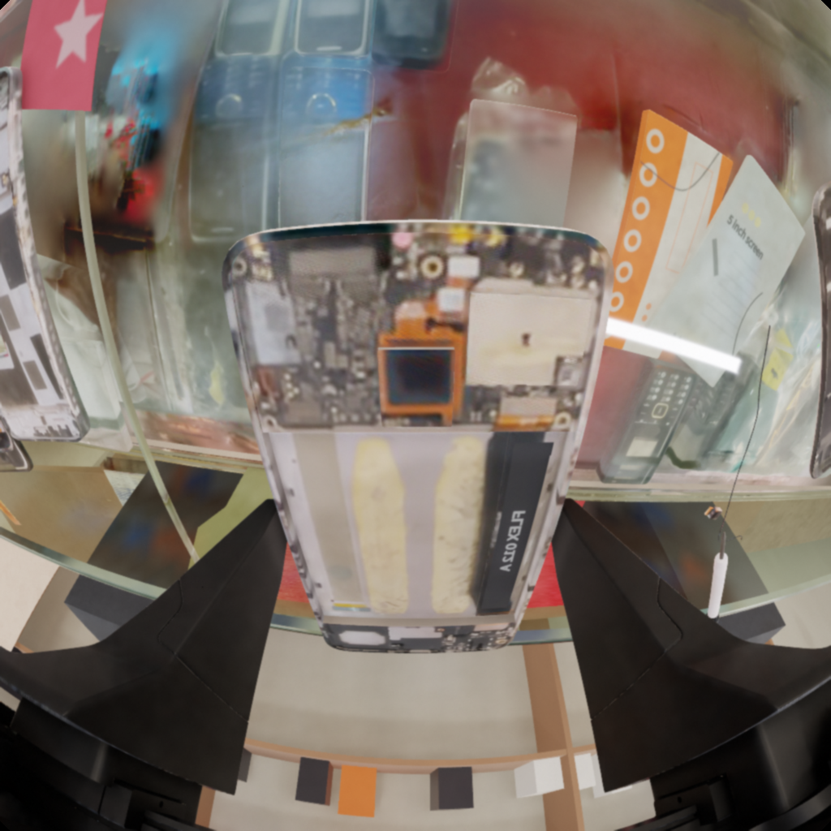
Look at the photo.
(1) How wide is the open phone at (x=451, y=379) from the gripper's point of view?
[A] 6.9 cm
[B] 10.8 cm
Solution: A
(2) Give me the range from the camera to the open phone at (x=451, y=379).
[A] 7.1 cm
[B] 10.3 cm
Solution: A
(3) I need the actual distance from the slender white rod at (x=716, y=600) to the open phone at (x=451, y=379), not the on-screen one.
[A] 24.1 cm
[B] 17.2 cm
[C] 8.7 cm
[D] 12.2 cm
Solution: A
